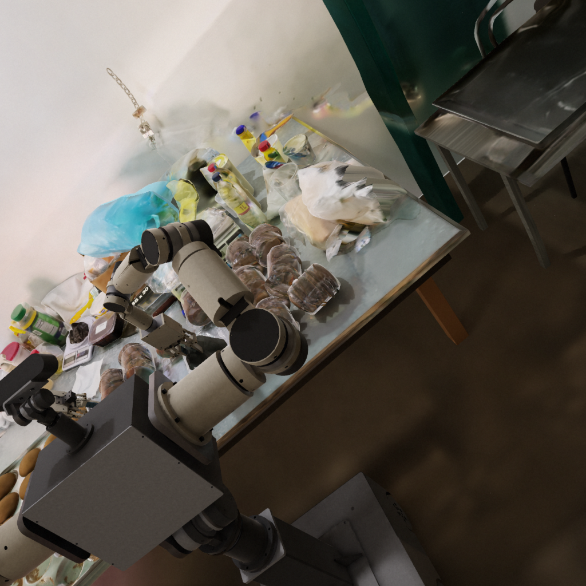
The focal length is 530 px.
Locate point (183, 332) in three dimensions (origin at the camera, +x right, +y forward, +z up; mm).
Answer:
(-299, 1454, -108)

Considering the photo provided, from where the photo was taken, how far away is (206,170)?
6.587 ft

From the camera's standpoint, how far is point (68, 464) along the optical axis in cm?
103.5

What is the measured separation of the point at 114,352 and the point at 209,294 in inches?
45.69

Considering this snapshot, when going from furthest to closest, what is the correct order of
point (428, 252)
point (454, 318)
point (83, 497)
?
point (454, 318)
point (428, 252)
point (83, 497)

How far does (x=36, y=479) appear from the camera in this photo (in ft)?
3.53

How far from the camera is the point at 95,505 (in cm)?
104.3

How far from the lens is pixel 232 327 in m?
1.03

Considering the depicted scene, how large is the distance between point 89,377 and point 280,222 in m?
0.94

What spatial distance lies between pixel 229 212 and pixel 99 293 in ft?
2.14

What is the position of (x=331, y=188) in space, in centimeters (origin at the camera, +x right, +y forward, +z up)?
(11.3, 157.3, 31.0)

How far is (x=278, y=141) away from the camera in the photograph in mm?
2102

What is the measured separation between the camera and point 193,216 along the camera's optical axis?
192.7 centimetres

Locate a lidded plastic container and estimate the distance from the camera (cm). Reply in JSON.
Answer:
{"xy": [102, 343], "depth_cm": 207.9}

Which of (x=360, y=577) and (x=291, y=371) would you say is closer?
(x=291, y=371)

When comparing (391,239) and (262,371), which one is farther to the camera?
(391,239)

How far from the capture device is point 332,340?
4.762ft

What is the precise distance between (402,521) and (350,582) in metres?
0.32
